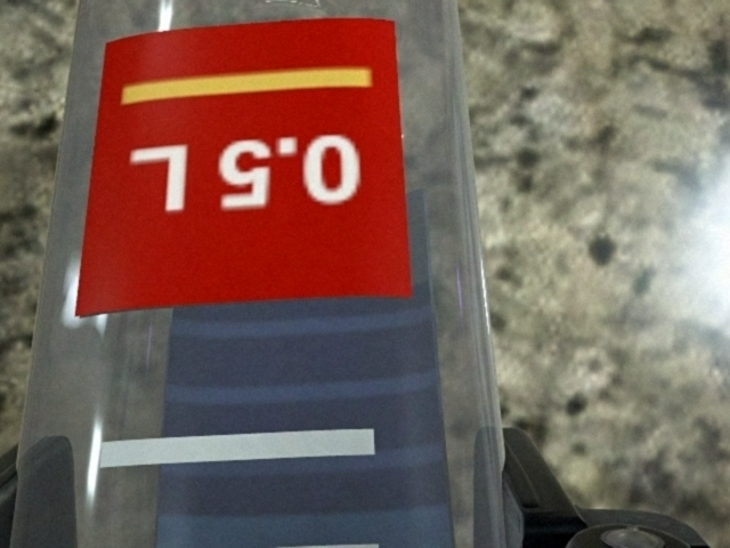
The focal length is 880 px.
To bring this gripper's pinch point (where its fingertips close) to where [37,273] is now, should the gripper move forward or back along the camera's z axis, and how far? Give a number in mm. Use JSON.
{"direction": "forward", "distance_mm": 50}

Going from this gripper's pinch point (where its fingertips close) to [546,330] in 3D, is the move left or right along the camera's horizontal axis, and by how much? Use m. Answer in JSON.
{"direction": "right", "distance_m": 0.048}

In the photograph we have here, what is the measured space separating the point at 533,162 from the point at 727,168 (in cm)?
4.0

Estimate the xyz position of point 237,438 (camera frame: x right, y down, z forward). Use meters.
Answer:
(-0.014, 0.018, 0.095)

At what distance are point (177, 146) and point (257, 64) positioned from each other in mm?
16

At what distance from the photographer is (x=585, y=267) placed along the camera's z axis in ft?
0.59

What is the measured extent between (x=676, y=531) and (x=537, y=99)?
114 millimetres

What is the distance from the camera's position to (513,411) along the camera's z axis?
6.83 inches

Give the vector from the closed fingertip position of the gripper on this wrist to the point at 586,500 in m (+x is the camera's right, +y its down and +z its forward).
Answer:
(0.055, 0.011, 0.042)

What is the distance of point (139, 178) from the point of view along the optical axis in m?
0.11

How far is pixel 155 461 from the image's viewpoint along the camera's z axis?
9.4 cm

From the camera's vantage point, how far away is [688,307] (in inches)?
7.01

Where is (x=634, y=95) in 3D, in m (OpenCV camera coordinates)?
(0.057, -0.038, 0.187)

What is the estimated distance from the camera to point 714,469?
0.17 metres

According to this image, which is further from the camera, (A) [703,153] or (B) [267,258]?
(A) [703,153]

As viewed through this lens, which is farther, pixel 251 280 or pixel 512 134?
pixel 512 134

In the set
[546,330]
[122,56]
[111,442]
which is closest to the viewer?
[111,442]

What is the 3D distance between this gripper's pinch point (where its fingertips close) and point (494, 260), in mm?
73

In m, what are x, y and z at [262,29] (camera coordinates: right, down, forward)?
(-0.014, -0.033, 0.118)

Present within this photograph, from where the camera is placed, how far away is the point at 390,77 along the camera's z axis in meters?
0.12

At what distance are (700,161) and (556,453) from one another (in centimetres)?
6.8

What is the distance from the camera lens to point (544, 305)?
178 mm

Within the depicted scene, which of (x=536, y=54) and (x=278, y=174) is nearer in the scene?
(x=278, y=174)

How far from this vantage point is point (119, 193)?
109mm

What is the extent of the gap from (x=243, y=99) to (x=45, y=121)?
8.9 centimetres

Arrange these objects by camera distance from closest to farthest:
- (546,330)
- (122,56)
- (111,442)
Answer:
1. (111,442)
2. (122,56)
3. (546,330)
